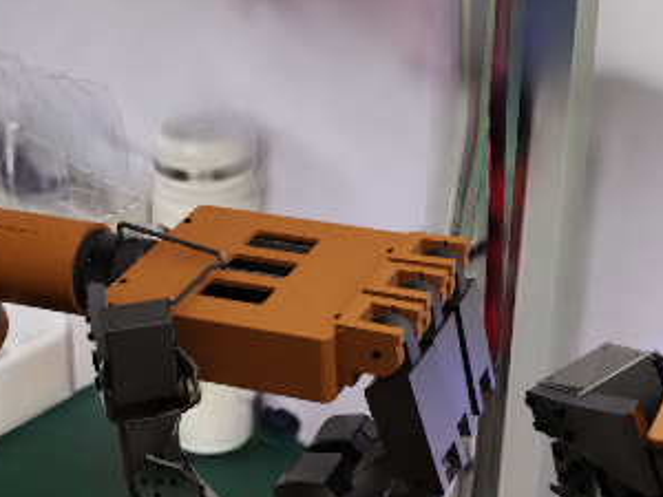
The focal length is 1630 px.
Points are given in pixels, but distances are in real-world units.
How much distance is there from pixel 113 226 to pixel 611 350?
32.09 inches

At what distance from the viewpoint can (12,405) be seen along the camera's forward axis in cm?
128.8

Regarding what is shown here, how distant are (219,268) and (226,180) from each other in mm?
350

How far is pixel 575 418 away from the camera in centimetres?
51.2

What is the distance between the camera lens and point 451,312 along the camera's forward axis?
80.1 cm

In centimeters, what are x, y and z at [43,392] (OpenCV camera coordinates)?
(-23.3, 11.6, 131.1)

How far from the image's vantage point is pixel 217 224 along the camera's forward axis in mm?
861

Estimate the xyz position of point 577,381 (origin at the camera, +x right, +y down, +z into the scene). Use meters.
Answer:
(0.079, 0.043, 0.524)

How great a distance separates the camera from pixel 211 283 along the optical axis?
0.821 meters

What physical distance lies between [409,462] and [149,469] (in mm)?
122

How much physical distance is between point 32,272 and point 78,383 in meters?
0.504

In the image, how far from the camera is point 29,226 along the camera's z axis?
85.2 centimetres

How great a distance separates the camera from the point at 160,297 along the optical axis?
0.790 m

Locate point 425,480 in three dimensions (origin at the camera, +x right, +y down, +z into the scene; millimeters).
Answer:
(44, 110, 767)

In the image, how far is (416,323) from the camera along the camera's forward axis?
0.762 m

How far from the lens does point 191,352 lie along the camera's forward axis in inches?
30.72
